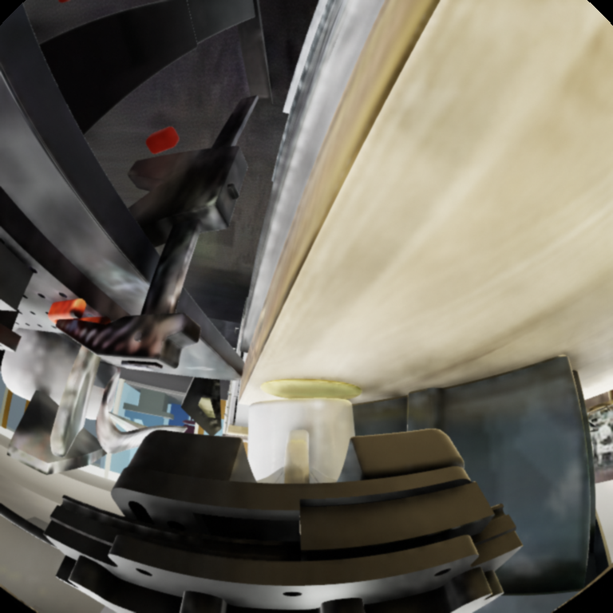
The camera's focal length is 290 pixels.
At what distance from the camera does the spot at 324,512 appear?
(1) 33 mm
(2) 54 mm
(1)
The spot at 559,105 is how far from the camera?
25 mm
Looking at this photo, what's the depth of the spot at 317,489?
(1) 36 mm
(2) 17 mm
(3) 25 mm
(1)
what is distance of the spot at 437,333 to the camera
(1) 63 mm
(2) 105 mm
(2)
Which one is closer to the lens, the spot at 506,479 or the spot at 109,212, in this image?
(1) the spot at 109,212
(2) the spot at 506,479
(1)
